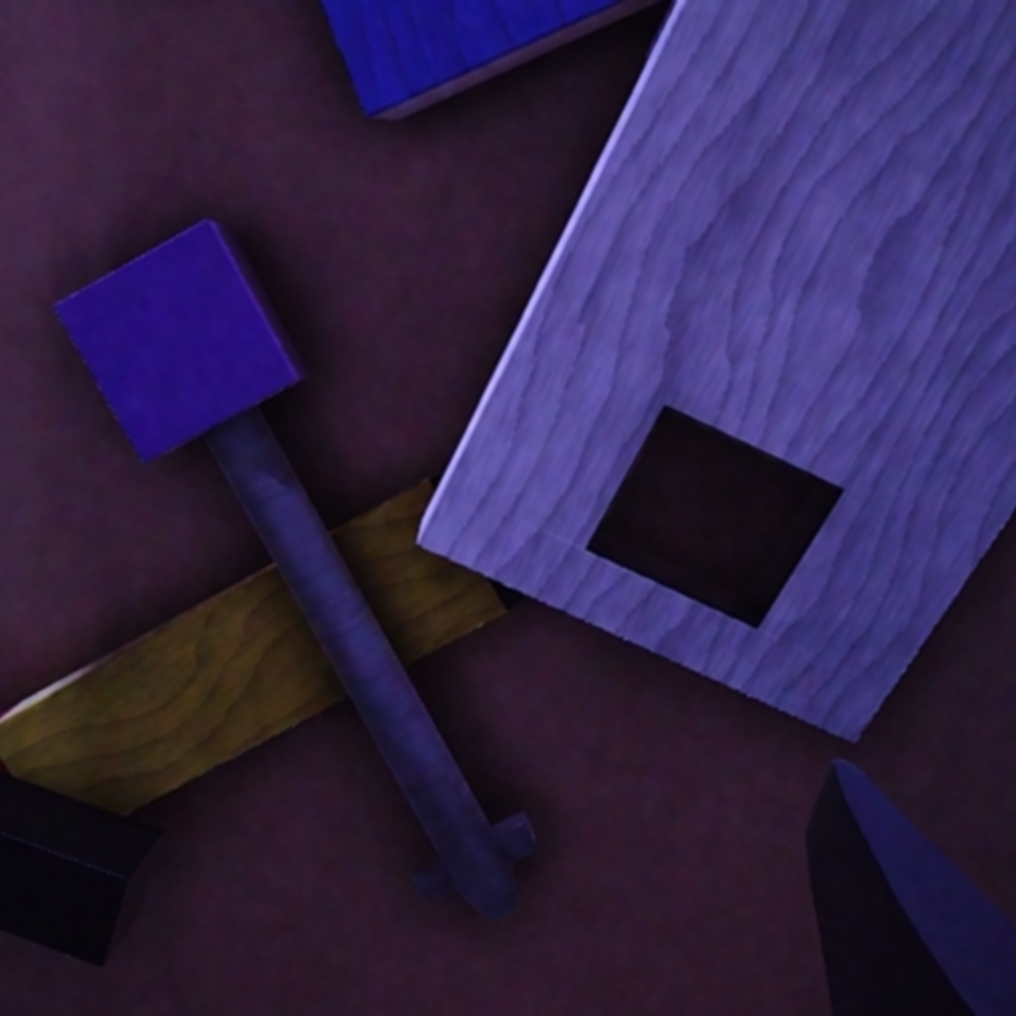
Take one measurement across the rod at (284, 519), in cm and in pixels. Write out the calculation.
Real span ≈ 12.2 cm
Endpoints: (136, 259), (509, 911)
Span in pixels = √((509 − 136)² + (911 − 259)²) = 751 px
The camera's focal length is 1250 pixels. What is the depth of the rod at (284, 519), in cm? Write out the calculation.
Distance = focal length × real span / span in pixels = 1250 × 12.2 / 751 = 20.3 cm
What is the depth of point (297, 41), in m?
0.196
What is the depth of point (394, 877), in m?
0.232
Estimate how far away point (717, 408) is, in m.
0.170
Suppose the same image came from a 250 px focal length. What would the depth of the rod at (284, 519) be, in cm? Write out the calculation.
Distance = focal length × real span / span in pixels = 250 × 12.2 / 751 = 4.1 cm
